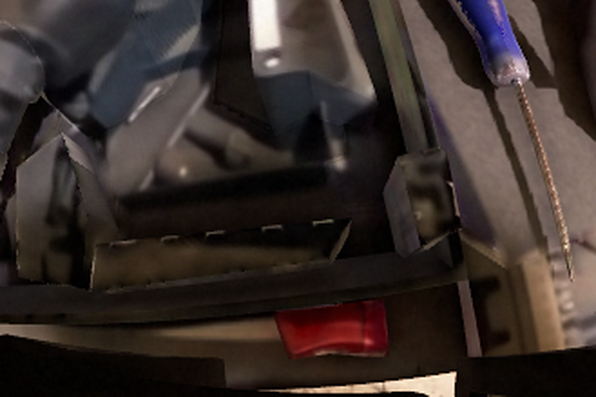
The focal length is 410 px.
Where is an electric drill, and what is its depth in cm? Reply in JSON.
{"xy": [69, 42], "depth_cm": 15.9}
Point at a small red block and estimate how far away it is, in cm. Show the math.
Pixel: (354, 330)
Edge pixels: (280, 337), (387, 327)
Size in pixels = √((387 - 280)² + (337 - 327)²) = 107 px
Actual size ≈ 4.5 cm
Distance = focal length × actual size / size in pixels = 410 × 4.5 / 107 = 17.2 cm
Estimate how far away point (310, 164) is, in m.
0.21
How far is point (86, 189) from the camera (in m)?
0.18
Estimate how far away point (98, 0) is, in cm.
15.6
